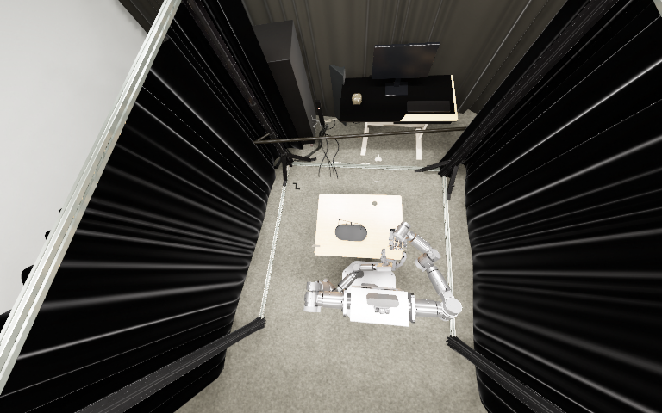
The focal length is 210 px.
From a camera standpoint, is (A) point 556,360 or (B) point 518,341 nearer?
(A) point 556,360

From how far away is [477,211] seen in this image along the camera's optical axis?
7.230ft

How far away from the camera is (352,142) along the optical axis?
2.96 m

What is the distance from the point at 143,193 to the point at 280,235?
164.5 centimetres

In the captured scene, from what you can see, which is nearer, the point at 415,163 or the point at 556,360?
the point at 556,360

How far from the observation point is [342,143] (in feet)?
9.77

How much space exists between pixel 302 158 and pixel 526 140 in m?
2.26

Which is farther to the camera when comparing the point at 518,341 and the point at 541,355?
the point at 518,341

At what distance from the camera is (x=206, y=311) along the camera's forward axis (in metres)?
1.91

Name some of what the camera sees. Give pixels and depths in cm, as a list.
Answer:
- black peg stand (352, 231): 191.9 cm

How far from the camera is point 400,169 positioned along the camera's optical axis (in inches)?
107.70

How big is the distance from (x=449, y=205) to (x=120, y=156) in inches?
116.16

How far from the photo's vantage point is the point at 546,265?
1.41 meters

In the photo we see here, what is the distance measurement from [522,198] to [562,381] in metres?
1.14

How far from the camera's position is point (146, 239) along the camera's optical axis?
1.20 metres

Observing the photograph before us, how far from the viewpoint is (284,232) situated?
2.67m

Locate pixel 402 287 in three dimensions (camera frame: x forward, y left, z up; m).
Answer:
(2.335, -0.816, -0.923)

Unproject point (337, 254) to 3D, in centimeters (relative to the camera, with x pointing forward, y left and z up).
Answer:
(187.7, -5.9, -43.6)
